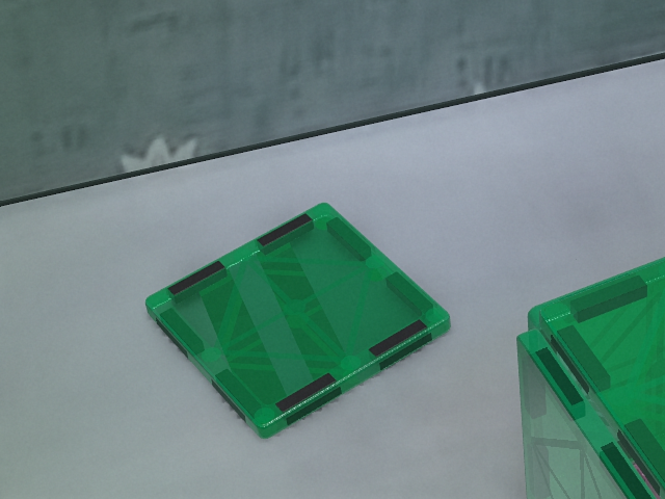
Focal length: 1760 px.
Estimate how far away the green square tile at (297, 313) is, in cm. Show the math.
True size ≈ 7.5 cm
Endpoints: (200, 372), (389, 259)
Apparent size = sqrt((389 - 200)^2 + (372 - 259)^2) = 220 px
Distance from the camera = focal length * true size / apparent size = 1760 * 7.5 / 220 = 60.0 cm
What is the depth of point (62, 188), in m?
0.640
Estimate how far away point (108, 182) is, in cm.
64.3
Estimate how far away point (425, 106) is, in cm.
65.5
